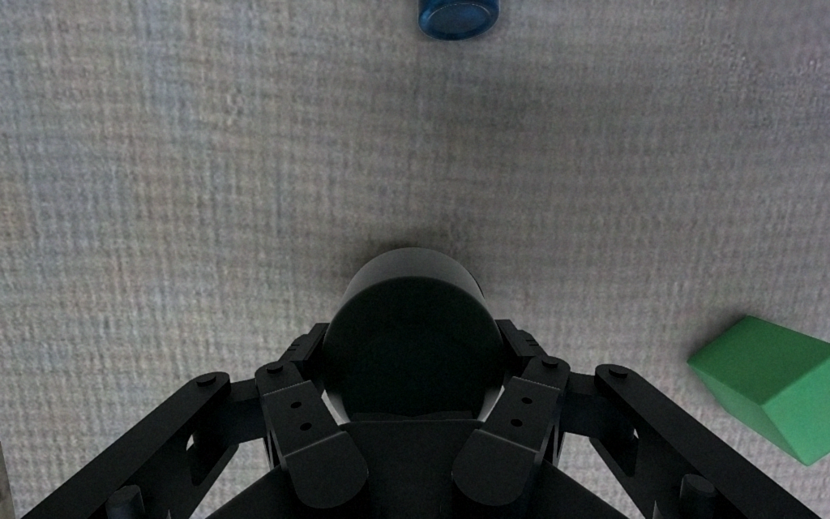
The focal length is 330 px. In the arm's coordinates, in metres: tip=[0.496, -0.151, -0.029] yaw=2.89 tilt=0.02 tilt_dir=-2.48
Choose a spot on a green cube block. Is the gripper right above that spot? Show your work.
Green cube block: at (752, 374)
Spot straight below the gripper: (412, 300)
Gap right in the image: about 0.195 m
Gap up in the image: about -0.039 m
Image right, in the arm's axes = (cos(yaw), sin(yaw)) = (cos(2.89), sin(2.89)) = (-0.969, 0.249)
Image up, in the arm's axes = (-sin(yaw), cos(yaw)) = (-0.249, -0.969)
Move = gap right * image right + gap up * image up = 0.195 * (-0.969, 0.249) + (-0.039) * (-0.249, -0.969) = (-0.179, 0.086) m
New position = tip + move = (0.496, -0.151) + (-0.179, 0.086) = (0.317, -0.065) m
Length of the move = sqrt((-0.179)^2 + 0.086^2) = 0.199 m
Lined up (within 0.02 m)? 0.199 >= 0.02, so no
